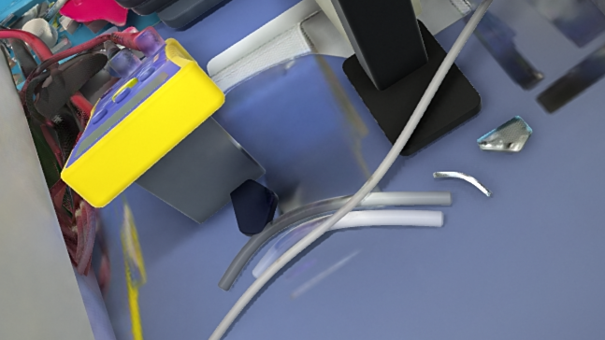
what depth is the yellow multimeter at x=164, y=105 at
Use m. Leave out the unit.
0.257
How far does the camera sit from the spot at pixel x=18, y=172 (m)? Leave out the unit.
0.303
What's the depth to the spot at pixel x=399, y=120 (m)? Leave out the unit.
0.320
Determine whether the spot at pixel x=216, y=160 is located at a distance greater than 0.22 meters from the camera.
Yes
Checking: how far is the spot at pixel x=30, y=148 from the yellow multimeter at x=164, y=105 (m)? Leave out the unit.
0.109
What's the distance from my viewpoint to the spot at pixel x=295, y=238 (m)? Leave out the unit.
0.315
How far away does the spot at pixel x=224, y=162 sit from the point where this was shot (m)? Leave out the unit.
0.315
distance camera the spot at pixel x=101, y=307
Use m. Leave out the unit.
0.339
